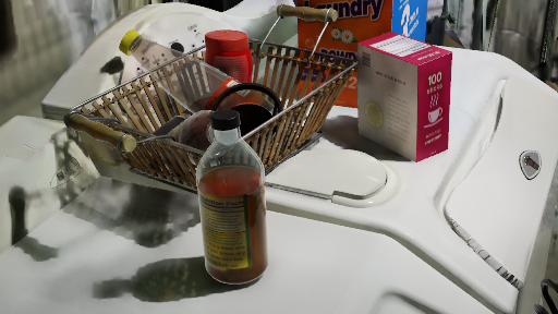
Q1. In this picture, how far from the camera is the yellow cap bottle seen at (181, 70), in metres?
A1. 0.979 m, roughly.

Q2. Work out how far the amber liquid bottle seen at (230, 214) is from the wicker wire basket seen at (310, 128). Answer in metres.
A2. That's roughly 0.310 m.

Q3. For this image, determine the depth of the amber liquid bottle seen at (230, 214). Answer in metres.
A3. About 0.709 m from the camera.

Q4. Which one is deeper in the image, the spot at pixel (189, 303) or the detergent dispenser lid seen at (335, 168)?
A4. The detergent dispenser lid seen at (335, 168), it's more distant.

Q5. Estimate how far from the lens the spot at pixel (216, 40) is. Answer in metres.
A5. 1.006 m or so.

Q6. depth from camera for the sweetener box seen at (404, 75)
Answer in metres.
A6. Looks like 0.944 m.

